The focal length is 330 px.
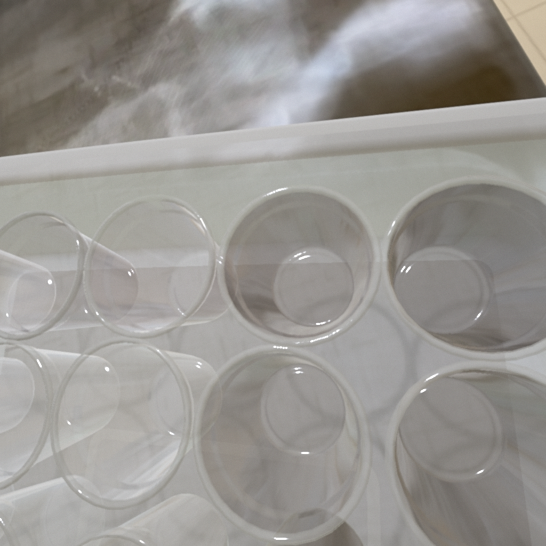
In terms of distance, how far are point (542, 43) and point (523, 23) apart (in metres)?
0.087

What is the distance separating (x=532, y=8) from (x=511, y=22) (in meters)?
0.070

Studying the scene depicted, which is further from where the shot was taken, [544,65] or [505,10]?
[505,10]

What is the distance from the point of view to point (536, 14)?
3.102 ft

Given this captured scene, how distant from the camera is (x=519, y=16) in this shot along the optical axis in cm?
95.7

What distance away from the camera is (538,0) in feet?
3.125

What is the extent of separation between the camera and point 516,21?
37.61 inches

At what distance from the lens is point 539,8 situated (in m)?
0.947

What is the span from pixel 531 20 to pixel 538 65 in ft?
0.508

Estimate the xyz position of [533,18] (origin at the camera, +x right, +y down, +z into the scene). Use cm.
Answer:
(75.6, -73.9, 94.5)

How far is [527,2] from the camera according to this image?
0.960 meters

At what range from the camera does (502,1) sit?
0.979 metres

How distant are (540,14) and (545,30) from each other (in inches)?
2.19

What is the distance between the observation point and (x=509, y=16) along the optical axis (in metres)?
0.964

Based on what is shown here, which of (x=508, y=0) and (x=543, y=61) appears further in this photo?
(x=508, y=0)

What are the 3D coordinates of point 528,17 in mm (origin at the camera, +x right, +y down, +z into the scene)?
(744, -746, 950)
